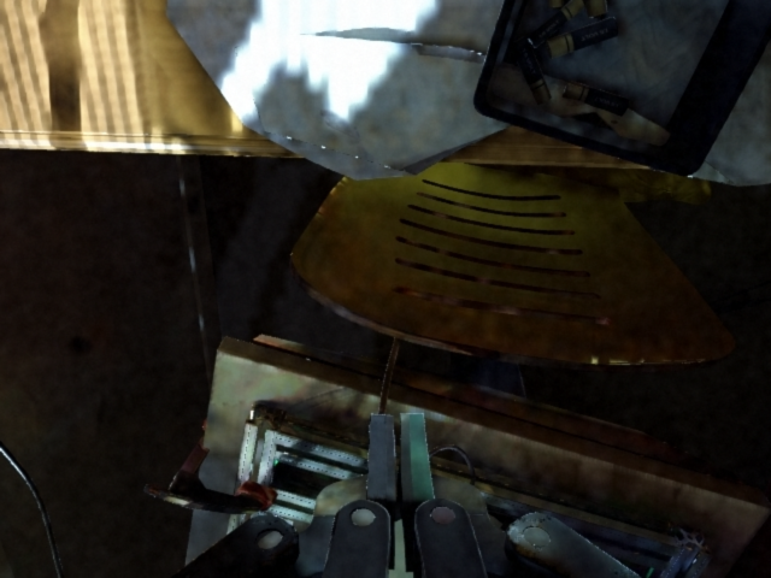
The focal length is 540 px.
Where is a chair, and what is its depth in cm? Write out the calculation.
Pixel: (557, 282)
Opposite edges: (300, 237), (697, 291)
Size in pixels = √((697 − 300)² + (291 − 237)²) = 401 px
Real size ≈ 40.3 cm
Depth = focal length × real size ÷ size in pixels = 540 × 40.3 ÷ 401 = 54.3 cm
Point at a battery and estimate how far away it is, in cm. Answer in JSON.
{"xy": [548, 29], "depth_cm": 40.1}
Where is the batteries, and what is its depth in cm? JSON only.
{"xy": [552, 47], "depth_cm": 40.3}
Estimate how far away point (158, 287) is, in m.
1.162
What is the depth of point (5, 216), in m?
0.747
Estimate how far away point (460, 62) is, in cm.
42.0
